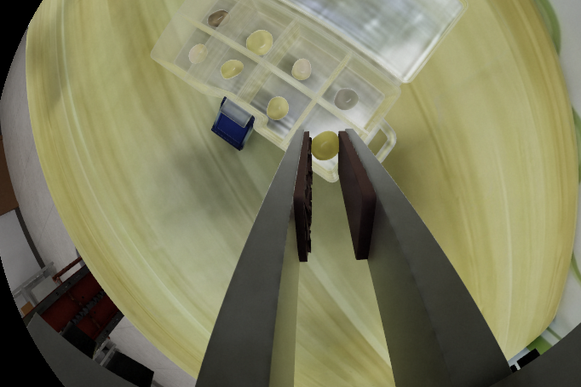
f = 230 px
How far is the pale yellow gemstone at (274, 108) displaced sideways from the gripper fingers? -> Left by 1.1 inches.
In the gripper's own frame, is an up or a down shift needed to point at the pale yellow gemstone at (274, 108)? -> Up.
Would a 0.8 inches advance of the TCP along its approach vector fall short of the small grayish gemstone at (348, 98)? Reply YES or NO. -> YES.
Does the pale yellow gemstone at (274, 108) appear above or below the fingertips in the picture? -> Above.
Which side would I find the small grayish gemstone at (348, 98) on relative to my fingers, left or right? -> Right.
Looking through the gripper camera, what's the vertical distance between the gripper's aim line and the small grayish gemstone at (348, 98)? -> Up by 0.8 inches.
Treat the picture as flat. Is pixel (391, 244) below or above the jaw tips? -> Below.
